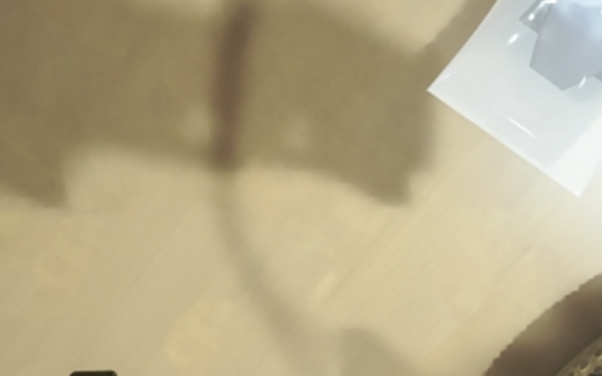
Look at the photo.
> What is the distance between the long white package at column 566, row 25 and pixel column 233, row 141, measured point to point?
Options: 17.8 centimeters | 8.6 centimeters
8.6 centimeters
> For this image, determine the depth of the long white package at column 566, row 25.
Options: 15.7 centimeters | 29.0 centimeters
15.7 centimeters
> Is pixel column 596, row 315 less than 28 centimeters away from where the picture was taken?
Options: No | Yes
Yes
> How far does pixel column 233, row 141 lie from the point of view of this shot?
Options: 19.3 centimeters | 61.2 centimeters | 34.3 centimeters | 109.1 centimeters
19.3 centimeters
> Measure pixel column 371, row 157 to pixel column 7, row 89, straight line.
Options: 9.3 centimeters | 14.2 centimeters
9.3 centimeters
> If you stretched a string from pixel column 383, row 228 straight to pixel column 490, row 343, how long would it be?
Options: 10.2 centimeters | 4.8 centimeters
4.8 centimeters
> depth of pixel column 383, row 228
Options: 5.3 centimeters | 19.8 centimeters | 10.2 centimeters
19.8 centimeters
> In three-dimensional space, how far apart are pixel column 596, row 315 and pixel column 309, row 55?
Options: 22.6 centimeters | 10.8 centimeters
10.8 centimeters
